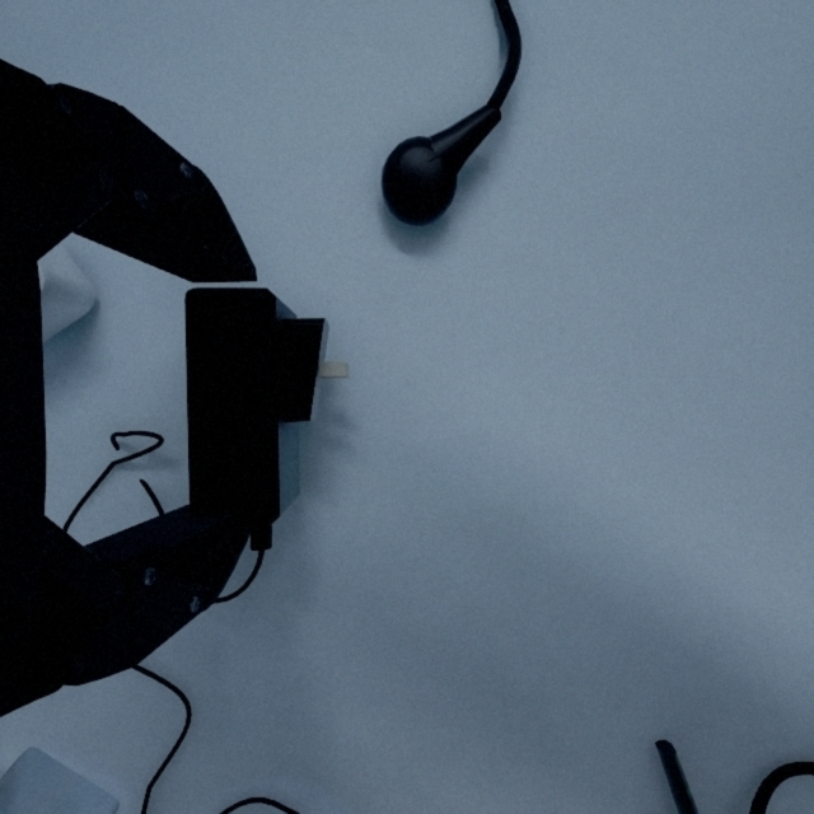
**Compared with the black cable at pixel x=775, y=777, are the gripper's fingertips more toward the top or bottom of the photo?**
top

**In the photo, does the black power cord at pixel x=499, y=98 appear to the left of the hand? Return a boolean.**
false

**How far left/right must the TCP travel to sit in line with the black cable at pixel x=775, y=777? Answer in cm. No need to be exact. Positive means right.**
25

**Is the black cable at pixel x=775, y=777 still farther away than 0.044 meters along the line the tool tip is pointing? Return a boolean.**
true

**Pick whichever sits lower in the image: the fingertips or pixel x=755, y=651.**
pixel x=755, y=651

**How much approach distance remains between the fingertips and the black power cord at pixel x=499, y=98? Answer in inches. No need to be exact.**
1

